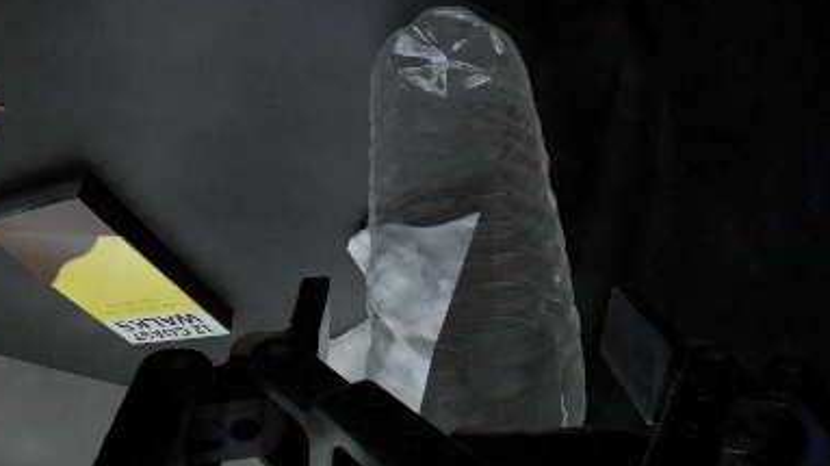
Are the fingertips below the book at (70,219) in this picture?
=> Yes.
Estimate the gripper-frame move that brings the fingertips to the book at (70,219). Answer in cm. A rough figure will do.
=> Move the gripper 19 cm to the left, 2 cm down and 14 cm forward.
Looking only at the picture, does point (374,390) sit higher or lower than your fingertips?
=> In the picture, point (374,390) appears lower than the fingertips.
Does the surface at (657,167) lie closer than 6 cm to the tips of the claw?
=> No
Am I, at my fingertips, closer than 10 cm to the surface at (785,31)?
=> No
